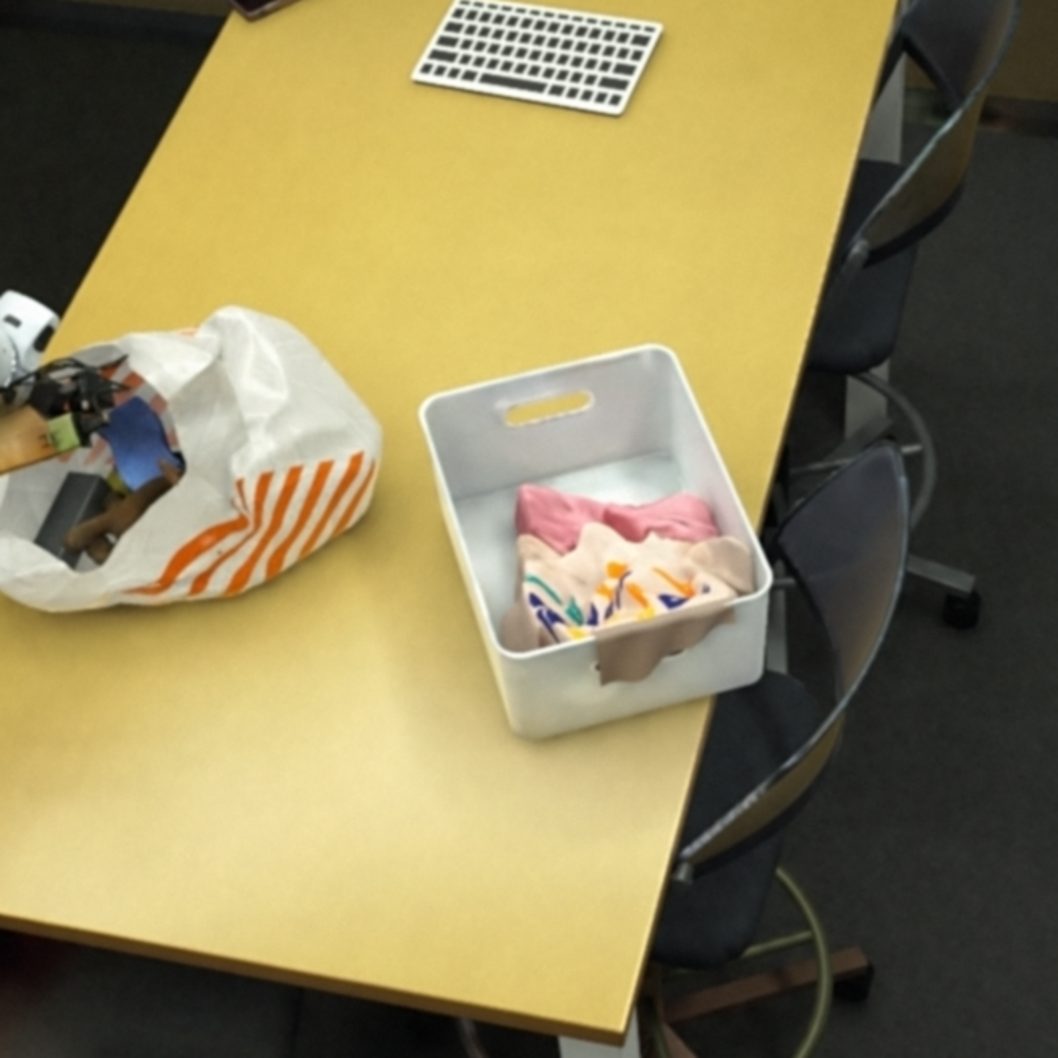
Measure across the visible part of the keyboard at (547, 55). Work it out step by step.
True size ≈ 30.4 cm
Endpoints: (433, 36), (643, 71)
Size in pixels = √((643 − 433)² + (71 − 36)²) = 213 px
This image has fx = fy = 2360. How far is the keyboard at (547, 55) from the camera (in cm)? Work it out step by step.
Distance from the camera = focal length × true size / size in pixels = 2360 × 30.4 / 213 = 336.8 cm
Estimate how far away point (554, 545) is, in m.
2.571
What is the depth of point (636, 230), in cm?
300.9
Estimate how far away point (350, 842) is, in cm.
243.1
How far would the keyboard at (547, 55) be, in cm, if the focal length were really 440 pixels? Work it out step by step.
Distance from the camera = focal length × true size / size in pixels = 440 × 30.4 / 213 = 62.8 cm
